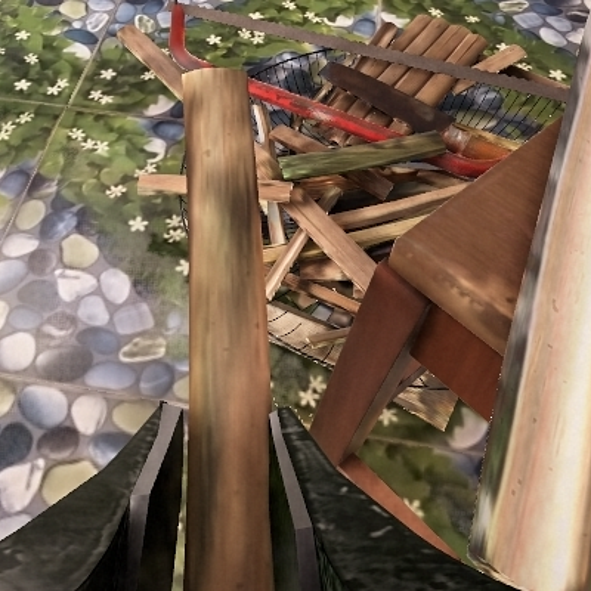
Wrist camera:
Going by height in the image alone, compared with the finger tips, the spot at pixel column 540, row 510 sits lower.
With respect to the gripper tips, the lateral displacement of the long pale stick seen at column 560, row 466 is 11.3 cm right.
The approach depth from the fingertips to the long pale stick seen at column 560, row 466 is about 3.3 cm.
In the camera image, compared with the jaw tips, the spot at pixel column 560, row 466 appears lower.
